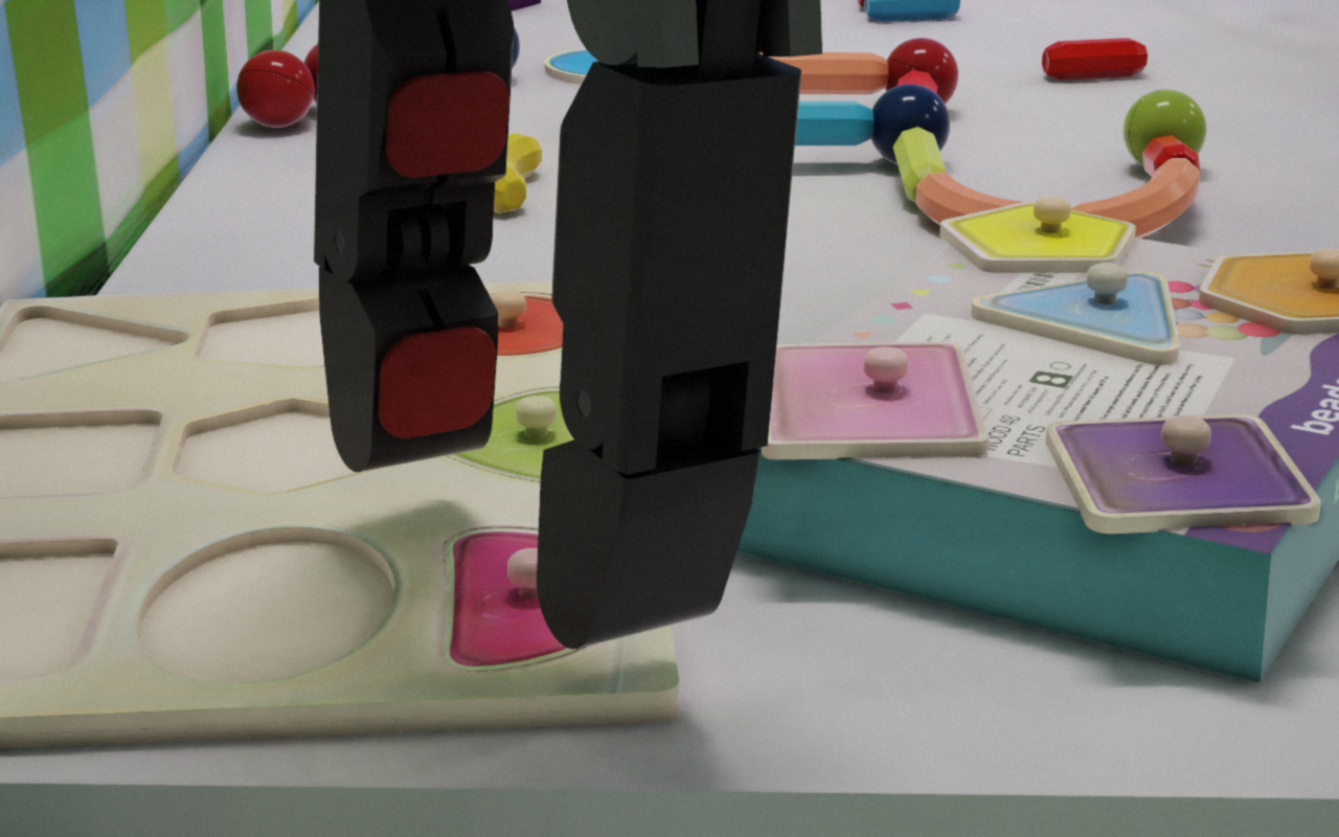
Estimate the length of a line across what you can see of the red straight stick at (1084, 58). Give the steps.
True size ≈ 5.3 cm
Opposite edges: (1041, 61), (1147, 56)
Size in the image = sqrt((1147 - 1041)^2 + (61 - 56)^2) = 106 px
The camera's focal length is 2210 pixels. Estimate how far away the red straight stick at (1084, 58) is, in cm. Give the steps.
Distance from the camera = focal length * true size / size in the image = 2210 * 5.3 / 106 = 110.5 cm
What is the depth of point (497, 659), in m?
0.555
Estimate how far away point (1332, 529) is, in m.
0.609
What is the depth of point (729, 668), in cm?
56.9
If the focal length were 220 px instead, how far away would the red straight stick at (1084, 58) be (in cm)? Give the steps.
Distance from the camera = focal length * true size / size in the image = 220 * 5.3 / 106 = 11.0 cm
